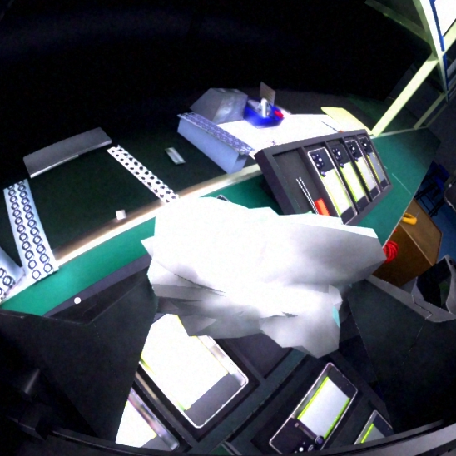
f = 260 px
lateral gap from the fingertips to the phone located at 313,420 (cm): 10.5 to the right
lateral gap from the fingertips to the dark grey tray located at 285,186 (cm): 7.2 to the right
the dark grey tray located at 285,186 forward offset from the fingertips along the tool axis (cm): 31.6
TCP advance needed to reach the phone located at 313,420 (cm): 8.3
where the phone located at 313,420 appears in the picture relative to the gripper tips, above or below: below
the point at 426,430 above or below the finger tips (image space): below
